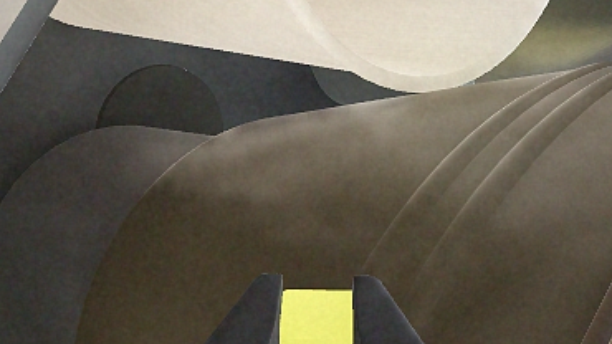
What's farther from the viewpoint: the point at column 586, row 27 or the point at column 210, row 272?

The point at column 586, row 27

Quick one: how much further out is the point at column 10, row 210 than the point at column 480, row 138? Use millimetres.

Approximately 255mm

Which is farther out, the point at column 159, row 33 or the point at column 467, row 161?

The point at column 159, row 33

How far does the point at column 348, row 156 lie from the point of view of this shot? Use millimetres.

Approximately 275mm

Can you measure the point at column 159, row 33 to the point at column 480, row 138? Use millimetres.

Approximately 216mm

